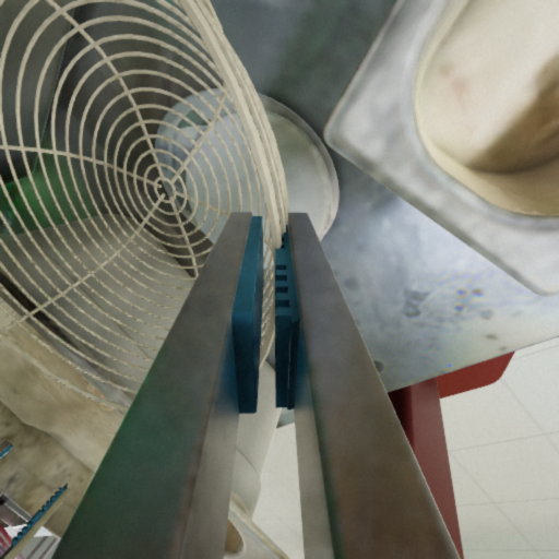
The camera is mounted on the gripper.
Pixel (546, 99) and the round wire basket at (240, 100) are 6in apart.
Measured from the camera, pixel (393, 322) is 10in away.
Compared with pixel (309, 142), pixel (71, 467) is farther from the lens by 14in.
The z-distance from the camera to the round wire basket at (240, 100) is 2in.
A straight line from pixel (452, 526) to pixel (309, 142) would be 23in long.
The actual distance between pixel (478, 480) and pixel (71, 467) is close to 69in.
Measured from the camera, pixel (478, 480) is 57in away.
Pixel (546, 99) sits 5in from the camera.
